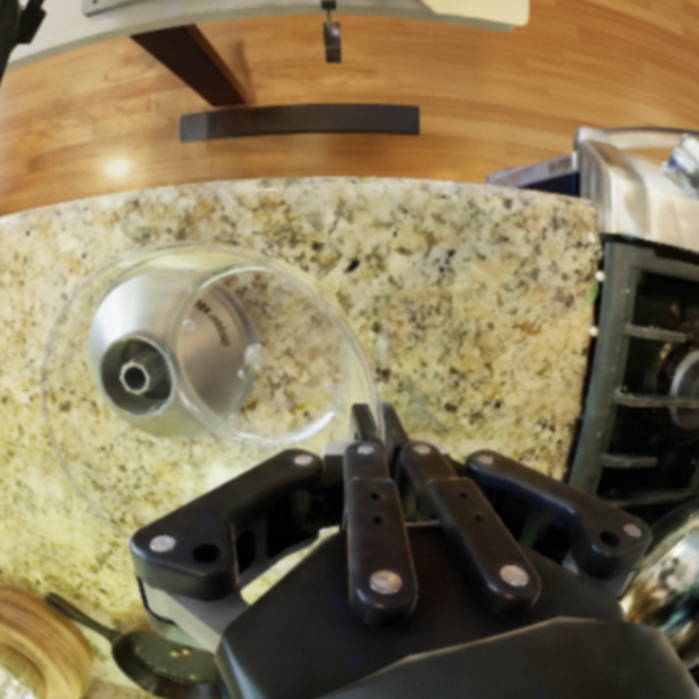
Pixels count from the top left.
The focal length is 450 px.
Taking point <500, 608> as the reference, point <362, 329> is farther away by 10.8 inches.
From the camera's viewpoint, the farther of the stove grate at pixel <603, 410> and point <267, 484> is the stove grate at pixel <603, 410>.
The direct distance between point <267, 484> and the stove grate at pixel <603, 410> works out to 13.3 inches.
In this photo, of point <236, 596> and point <113, 635>, the one closer to the camera is point <236, 596>.
Point <44, 632> is farther from the camera than point <253, 528> by 10.6 inches.
Point <236, 596> lies at a distance from point <253, 528> of about 0.9 inches.
